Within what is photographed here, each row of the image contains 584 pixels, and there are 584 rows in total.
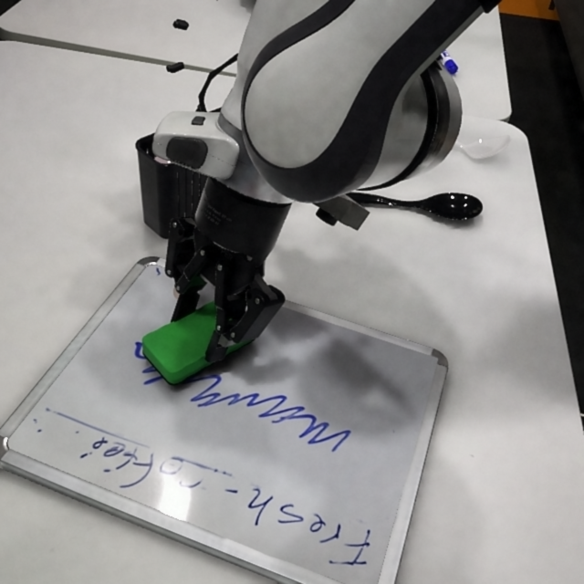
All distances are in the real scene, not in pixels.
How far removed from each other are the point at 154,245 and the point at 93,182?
14.9 cm

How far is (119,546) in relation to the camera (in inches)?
20.65

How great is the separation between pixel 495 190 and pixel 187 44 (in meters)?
0.606

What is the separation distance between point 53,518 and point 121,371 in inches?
5.80

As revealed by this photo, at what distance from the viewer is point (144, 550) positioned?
1.718ft

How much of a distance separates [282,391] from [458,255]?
1.058 feet

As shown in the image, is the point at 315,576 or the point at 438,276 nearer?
the point at 315,576

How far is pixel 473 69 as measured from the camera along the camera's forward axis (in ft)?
3.965

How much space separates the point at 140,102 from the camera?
100.8 centimetres

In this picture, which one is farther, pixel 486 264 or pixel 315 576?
pixel 486 264

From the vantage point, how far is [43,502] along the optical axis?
1.785 feet

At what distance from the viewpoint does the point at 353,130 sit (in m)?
0.361

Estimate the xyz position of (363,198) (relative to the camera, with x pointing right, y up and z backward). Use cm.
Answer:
(9.5, 12.4, -86.9)

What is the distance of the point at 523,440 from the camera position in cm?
63.3

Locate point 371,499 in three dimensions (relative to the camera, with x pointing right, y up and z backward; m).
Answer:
(0.068, -0.178, -0.559)

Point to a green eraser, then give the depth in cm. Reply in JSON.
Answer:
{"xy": [175, 354], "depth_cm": 61.3}

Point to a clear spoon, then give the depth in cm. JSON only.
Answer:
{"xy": [490, 148], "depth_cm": 99.1}

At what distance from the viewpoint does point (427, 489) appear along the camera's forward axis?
0.586 m

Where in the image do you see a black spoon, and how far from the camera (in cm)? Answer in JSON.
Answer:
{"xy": [464, 209], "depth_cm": 87.9}

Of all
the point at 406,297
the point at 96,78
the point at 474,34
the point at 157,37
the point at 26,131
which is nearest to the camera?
the point at 406,297
